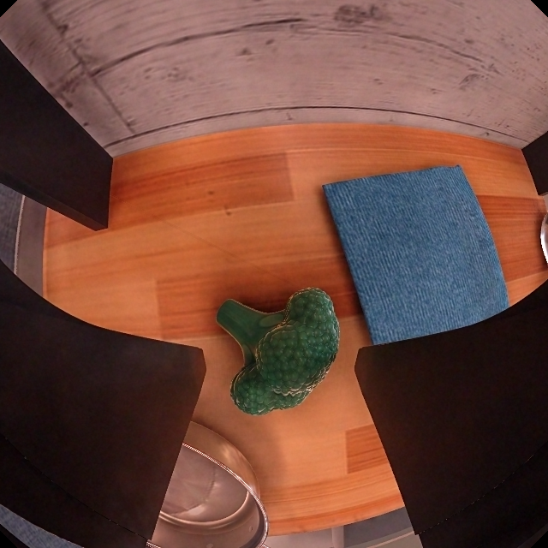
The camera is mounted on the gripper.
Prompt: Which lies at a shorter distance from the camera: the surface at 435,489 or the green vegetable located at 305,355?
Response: The surface at 435,489.

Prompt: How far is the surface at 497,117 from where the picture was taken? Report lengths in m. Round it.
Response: 0.10 m.

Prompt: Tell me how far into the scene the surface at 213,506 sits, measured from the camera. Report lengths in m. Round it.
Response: 0.10 m.

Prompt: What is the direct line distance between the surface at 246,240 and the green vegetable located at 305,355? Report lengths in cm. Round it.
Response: 6 cm.

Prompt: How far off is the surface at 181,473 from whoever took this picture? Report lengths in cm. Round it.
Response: 11 cm.

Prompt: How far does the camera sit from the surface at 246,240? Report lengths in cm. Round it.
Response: 12 cm.

